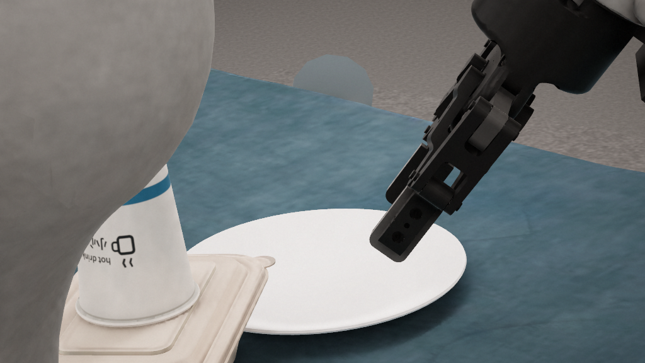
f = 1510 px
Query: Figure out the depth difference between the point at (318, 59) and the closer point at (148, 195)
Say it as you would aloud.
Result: one thousand seven hundred thirty-one millimetres
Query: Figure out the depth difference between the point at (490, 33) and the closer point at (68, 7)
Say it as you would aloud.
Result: three hundred ninety-seven millimetres
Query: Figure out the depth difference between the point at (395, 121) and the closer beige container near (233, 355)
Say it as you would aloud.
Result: four hundred twenty-nine millimetres
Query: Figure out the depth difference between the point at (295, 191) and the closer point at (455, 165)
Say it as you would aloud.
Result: four hundred seventy-six millimetres
